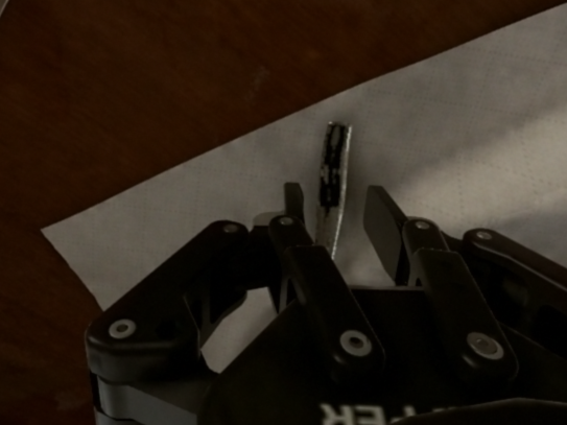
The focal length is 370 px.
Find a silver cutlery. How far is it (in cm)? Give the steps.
Pixel: (335, 195)
Endpoints: (317, 189), (345, 191)
Size in pixels = √((345 - 317)² + (191 - 189)²) = 28 px
Physical size ≈ 1.4 cm
Distance from the camera = focal length · physical size / size in pixels = 370 · 1.4 / 28 = 18.5 cm
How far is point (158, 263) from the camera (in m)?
0.21
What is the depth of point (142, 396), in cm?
7.5
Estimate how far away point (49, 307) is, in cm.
21.6
